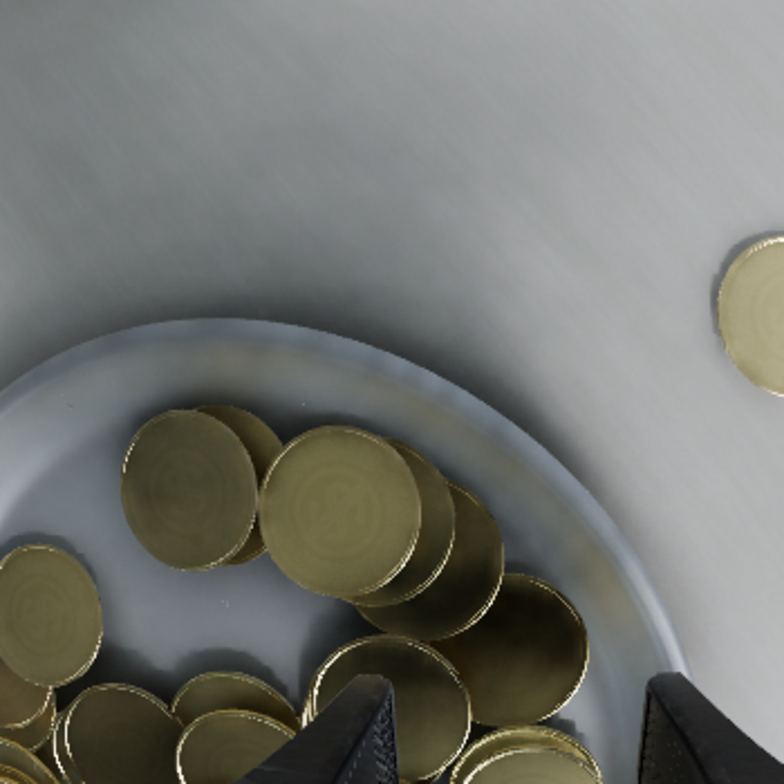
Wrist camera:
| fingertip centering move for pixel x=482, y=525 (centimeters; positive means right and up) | [-0.7, 2.3] |
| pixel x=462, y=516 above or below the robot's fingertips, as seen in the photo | above |
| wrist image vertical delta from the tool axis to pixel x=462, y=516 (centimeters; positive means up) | 2.5 |
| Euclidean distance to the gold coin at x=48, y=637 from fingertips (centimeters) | 11.2 |
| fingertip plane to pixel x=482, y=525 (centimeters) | 3.1 |
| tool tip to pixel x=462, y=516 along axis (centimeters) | 3.2 |
